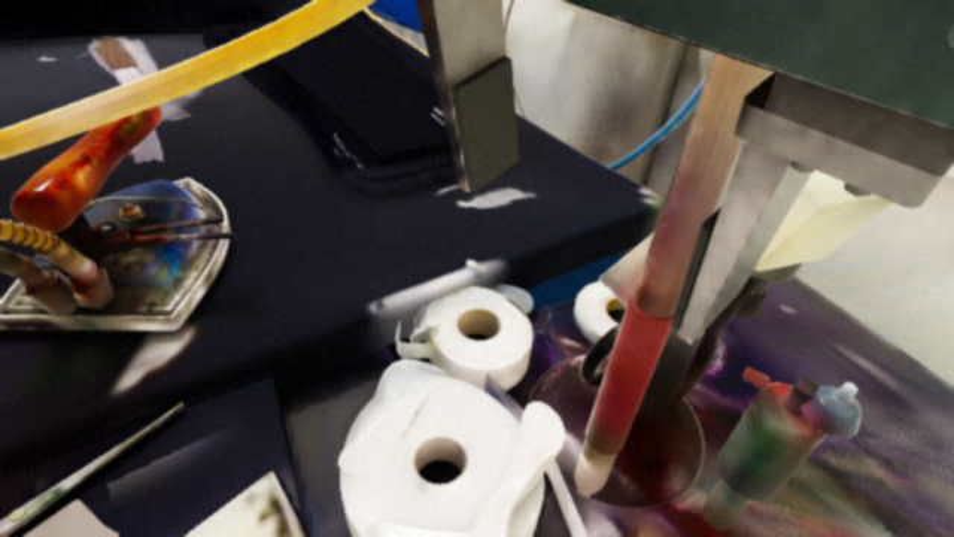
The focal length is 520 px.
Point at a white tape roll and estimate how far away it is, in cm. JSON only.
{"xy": [437, 325], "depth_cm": 43.0}
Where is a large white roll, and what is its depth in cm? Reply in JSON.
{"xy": [422, 404], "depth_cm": 37.3}
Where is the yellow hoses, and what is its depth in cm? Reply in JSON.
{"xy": [209, 64], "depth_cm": 17.4}
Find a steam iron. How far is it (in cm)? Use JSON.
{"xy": [163, 237], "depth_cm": 40.2}
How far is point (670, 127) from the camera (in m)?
0.529
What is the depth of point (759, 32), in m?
0.068
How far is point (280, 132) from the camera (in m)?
0.673
